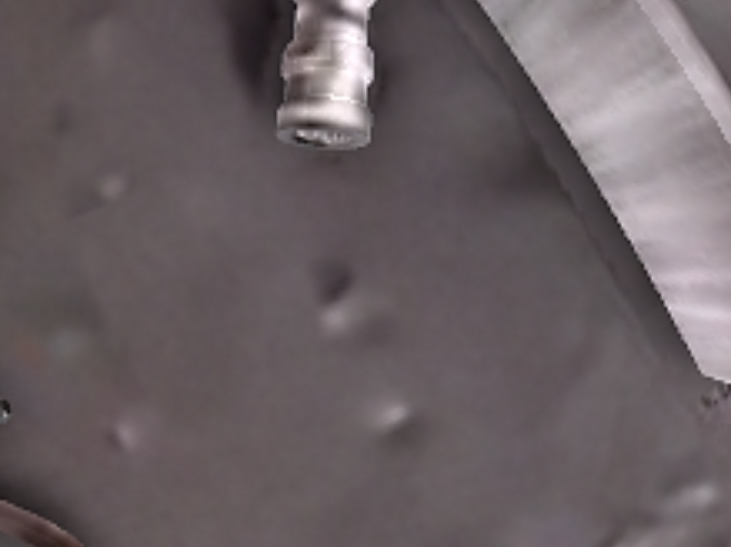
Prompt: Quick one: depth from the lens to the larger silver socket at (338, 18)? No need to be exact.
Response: 4 inches

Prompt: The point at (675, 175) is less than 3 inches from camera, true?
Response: No

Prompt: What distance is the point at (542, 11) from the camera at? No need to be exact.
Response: 4 inches

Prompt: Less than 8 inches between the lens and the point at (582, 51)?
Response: Yes

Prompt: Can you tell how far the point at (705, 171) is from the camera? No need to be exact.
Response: 3 inches

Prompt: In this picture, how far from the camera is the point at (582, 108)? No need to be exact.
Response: 4 inches

